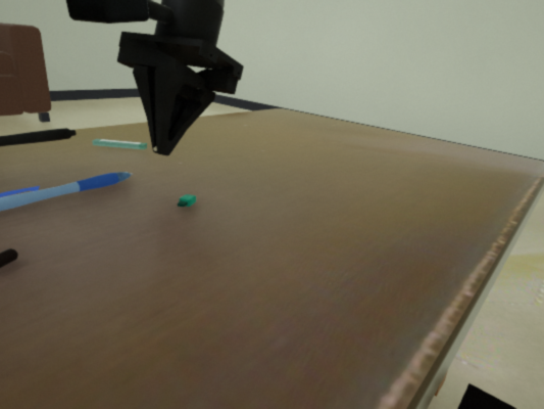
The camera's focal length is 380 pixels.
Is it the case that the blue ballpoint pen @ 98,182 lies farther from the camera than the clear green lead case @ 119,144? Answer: Nope.
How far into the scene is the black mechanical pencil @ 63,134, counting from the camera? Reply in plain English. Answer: 39.7 cm, roughly.
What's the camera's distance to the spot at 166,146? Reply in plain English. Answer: Approximately 37.4 cm.
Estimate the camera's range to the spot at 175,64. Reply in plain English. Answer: About 33.3 cm from the camera.
